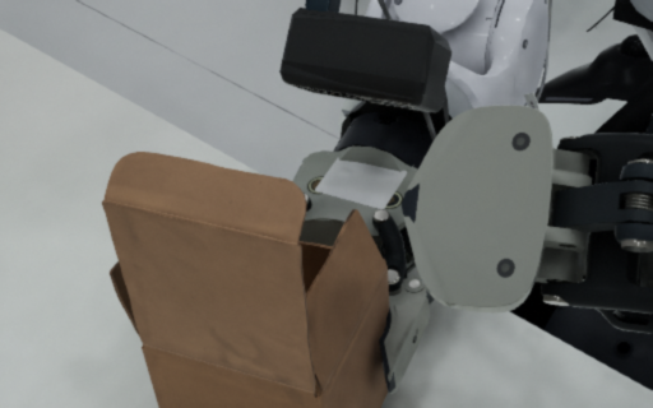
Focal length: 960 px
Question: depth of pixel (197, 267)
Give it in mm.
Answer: About 342 mm

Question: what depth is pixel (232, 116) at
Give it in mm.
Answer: About 1857 mm

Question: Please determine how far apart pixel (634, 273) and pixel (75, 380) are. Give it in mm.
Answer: About 313 mm

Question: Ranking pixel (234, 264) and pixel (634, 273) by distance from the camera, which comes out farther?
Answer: Pixel (234, 264)

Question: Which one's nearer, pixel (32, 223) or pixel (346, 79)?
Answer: Pixel (346, 79)

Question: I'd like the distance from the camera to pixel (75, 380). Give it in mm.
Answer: About 484 mm

